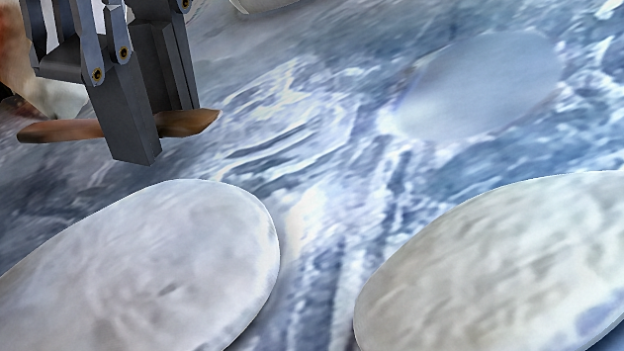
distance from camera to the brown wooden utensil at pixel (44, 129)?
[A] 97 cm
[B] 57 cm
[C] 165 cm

B

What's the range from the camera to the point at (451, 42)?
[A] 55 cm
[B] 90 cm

A

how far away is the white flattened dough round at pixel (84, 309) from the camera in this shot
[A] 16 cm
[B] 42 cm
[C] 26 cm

B

